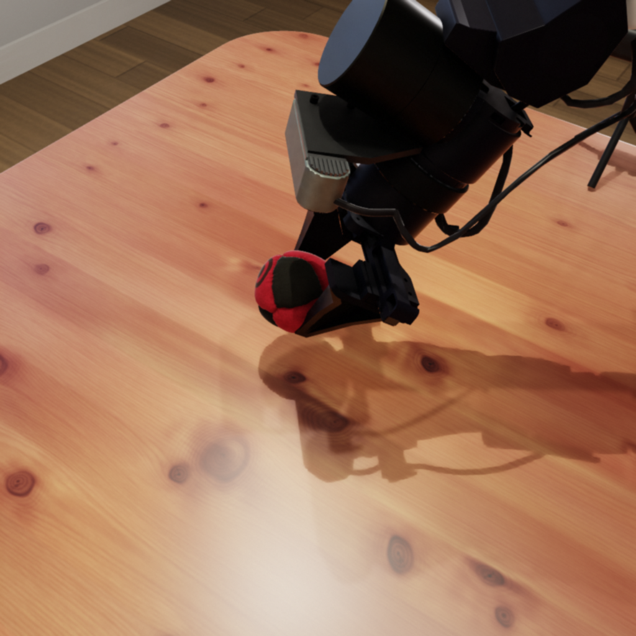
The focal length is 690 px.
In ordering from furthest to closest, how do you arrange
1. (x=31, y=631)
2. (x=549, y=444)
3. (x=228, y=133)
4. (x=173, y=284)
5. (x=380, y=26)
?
(x=228, y=133) → (x=173, y=284) → (x=549, y=444) → (x=31, y=631) → (x=380, y=26)

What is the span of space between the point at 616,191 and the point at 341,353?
35.3cm

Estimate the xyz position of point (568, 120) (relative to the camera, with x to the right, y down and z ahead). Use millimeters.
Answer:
(767, -606, 2124)

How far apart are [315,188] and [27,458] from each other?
0.286m

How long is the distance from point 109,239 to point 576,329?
0.417 m

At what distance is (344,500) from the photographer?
1.527 ft

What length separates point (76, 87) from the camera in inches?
86.42

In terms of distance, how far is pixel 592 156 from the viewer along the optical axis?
73.7 centimetres

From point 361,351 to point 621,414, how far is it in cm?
20.0

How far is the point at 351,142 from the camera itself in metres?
0.381

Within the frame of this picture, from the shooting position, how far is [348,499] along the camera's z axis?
46.6 centimetres

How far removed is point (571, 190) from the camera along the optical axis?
0.697m

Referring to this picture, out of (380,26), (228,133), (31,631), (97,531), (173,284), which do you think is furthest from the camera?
(228,133)

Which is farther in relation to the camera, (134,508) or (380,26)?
(134,508)

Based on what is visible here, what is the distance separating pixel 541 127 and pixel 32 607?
0.673 meters

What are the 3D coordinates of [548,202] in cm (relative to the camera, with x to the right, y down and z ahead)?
(22.7, -11.3, 68.3)

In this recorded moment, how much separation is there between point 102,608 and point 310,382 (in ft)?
0.689

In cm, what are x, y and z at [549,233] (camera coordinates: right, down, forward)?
(21.8, -8.0, 65.3)

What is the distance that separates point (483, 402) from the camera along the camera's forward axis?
0.521 meters

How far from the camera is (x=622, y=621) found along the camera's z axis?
416 mm

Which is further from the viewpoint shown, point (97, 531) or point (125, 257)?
point (125, 257)

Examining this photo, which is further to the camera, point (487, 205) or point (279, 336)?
point (279, 336)

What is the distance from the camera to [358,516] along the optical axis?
1.502ft
